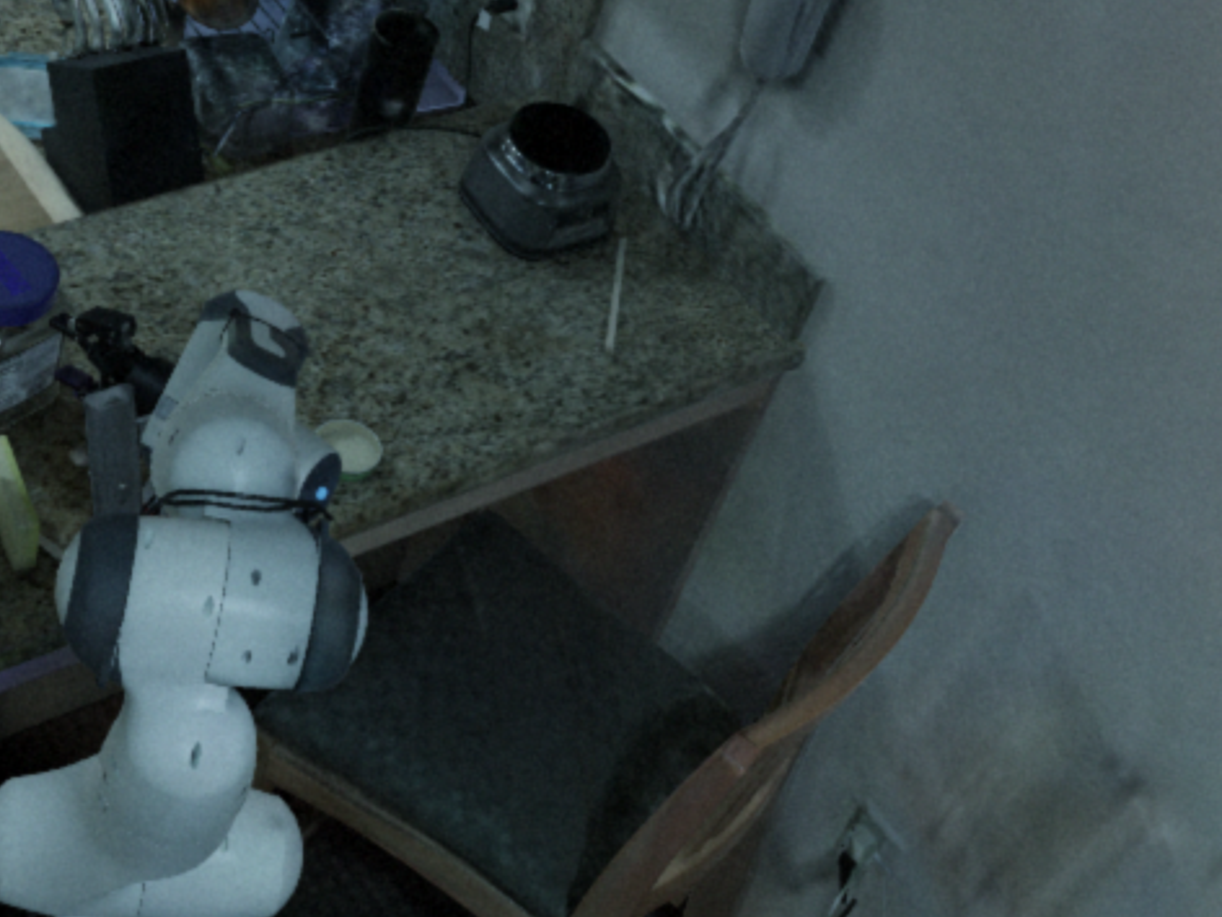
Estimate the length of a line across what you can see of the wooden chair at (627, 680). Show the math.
Actual span ≈ 50.7 cm
Edge pixels: (421, 564), (797, 777)
Apparent span = √((797 - 421)² + (777 - 564)²) = 432 px
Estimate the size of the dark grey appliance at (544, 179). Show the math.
Actual span ≈ 19.1 cm
Edge pixels: (491, 126), (605, 240)
Apparent span = √((605 - 491)² + (240 - 126)²) = 161 px
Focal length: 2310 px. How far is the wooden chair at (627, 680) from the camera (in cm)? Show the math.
Depth = focal length × actual span / apparent span = 2310 × 50.7 / 432 = 271.1 cm
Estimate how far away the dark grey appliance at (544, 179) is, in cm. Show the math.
Depth = focal length × actual span / apparent span = 2310 × 19.1 / 161 = 274.0 cm
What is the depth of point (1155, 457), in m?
2.33
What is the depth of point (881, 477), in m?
2.66
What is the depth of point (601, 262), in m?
2.75
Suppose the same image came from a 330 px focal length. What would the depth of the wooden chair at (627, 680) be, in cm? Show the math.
Depth = focal length × actual span / apparent span = 330 × 50.7 / 432 = 38.7 cm
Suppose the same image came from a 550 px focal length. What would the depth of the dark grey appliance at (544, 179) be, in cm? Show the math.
Depth = focal length × actual span / apparent span = 550 × 19.1 / 161 = 65.2 cm
